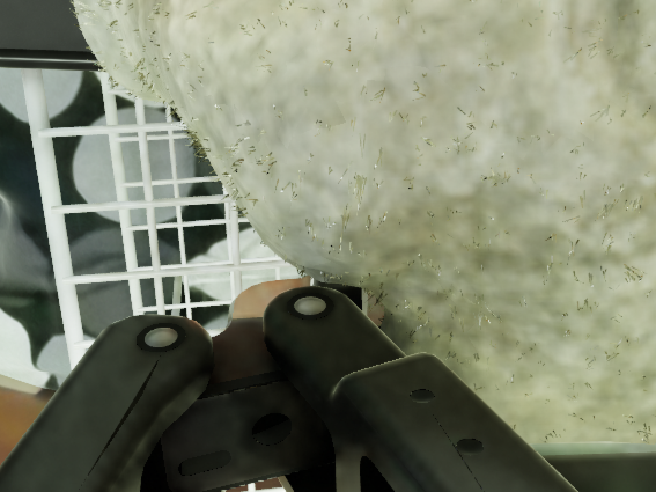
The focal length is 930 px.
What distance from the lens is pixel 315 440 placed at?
12.1 cm

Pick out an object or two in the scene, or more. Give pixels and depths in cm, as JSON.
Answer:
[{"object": "wire shelf", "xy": [52, 184], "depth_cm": 29.9}, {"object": "white toy", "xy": [376, 42], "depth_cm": 10.1}]

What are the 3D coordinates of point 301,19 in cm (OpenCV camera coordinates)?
(-0.3, -2.5, 10.3)

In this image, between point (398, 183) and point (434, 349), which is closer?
point (398, 183)

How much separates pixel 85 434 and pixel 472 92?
0.179 ft

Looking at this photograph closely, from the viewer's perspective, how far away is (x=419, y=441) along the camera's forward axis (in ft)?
0.28

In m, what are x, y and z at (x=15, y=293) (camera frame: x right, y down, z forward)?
(-0.258, 0.039, 0.778)

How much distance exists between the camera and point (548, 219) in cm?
10.6

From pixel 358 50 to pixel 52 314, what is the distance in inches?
27.69

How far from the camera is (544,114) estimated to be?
0.326ft

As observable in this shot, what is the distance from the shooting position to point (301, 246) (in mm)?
115

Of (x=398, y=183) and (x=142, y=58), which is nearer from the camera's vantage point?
(x=398, y=183)

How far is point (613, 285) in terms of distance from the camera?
0.364 ft

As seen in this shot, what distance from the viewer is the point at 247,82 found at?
107mm

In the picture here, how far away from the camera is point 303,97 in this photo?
0.341 feet

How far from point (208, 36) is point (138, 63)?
0.077 ft

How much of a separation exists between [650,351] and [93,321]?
663 millimetres
